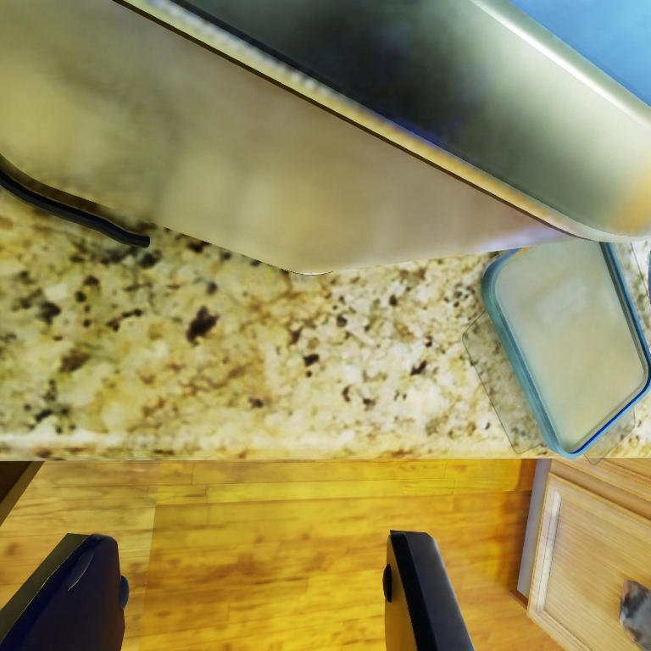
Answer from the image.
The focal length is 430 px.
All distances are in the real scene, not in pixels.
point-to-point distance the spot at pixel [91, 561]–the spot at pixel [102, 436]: 17.6 centimetres
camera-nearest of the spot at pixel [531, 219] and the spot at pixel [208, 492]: the spot at pixel [531, 219]
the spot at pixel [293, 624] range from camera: 126.2 centimetres
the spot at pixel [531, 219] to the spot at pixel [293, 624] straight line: 149.6 centimetres
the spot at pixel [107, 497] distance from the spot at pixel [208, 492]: 24.1 centimetres
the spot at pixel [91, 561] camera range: 6.3 centimetres
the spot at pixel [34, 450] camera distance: 20.8 centimetres
